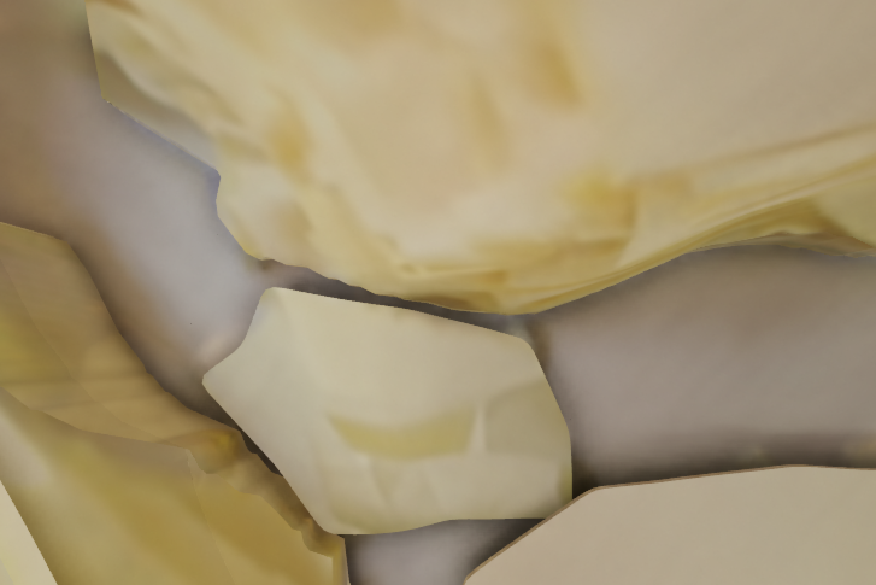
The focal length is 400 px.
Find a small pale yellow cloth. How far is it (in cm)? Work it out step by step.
Position in the image: (341, 395)
Edge pixels: (211, 394), (570, 454)
Size in pixels = √((570 − 211)² + (454 − 394)²) = 364 px
Real size ≈ 10.5 cm
Distance from the camera = focal length × real size / size in pixels = 400 × 10.5 / 364 = 11.5 cm
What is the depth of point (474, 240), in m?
0.092
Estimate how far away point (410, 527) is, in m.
0.112
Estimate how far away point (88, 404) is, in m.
0.099
